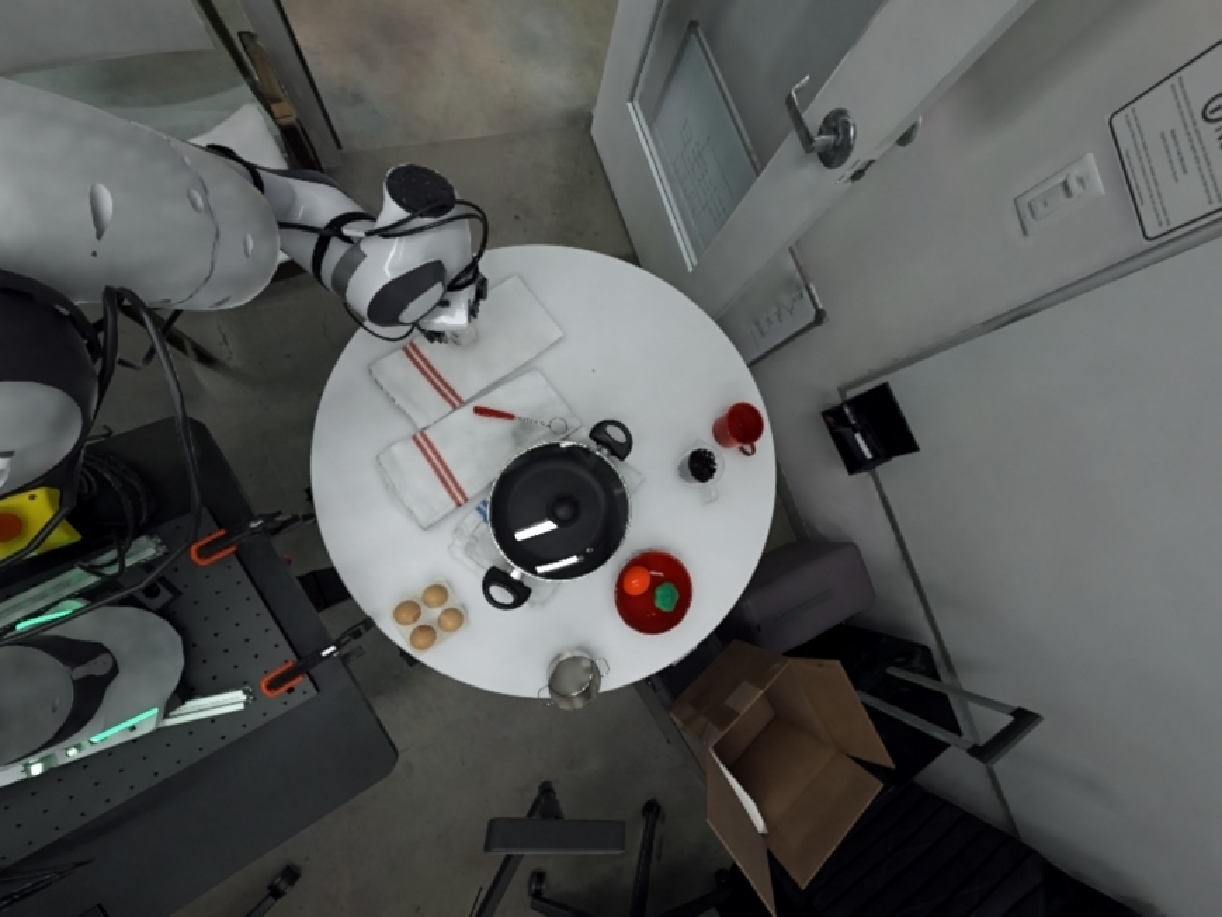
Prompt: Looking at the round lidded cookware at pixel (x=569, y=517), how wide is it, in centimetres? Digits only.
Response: 24.4

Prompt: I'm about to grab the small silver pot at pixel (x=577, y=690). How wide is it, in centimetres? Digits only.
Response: 10.0

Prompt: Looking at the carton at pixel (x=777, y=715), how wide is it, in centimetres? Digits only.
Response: 35.6

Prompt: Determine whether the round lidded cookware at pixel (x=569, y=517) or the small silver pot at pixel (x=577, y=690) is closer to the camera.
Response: round lidded cookware

